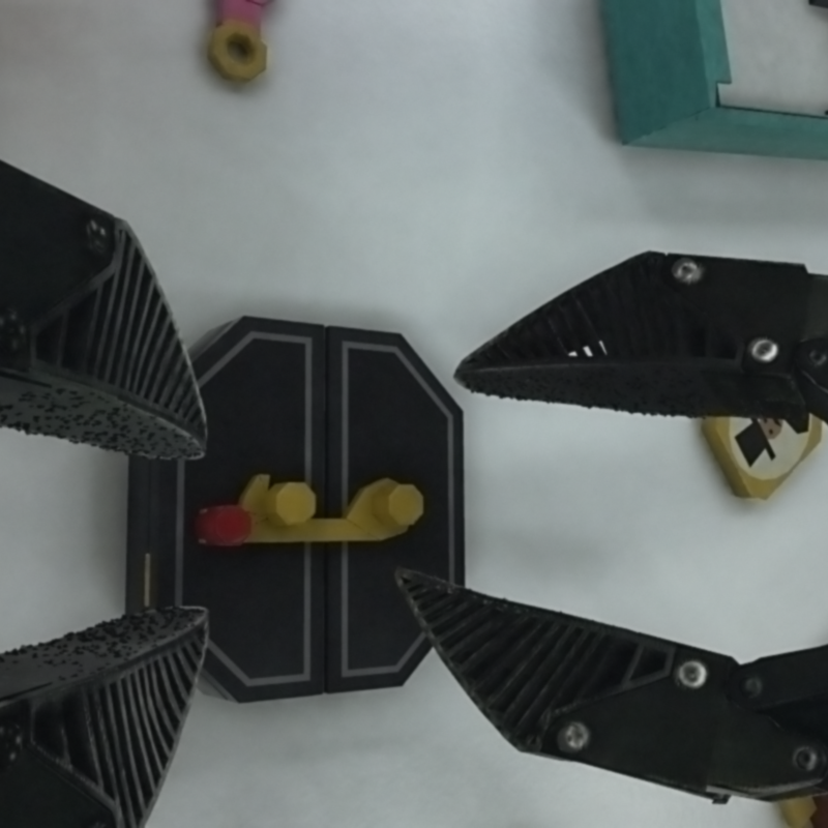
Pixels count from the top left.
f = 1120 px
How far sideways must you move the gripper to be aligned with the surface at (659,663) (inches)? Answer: 3.3 inches right.
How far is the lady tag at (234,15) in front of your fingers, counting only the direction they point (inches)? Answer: 2.3 inches.
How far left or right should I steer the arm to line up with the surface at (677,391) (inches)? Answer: 3.5 inches right.
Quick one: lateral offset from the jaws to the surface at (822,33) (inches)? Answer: 5.6 inches right.
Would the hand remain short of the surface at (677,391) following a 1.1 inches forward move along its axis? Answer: Yes.
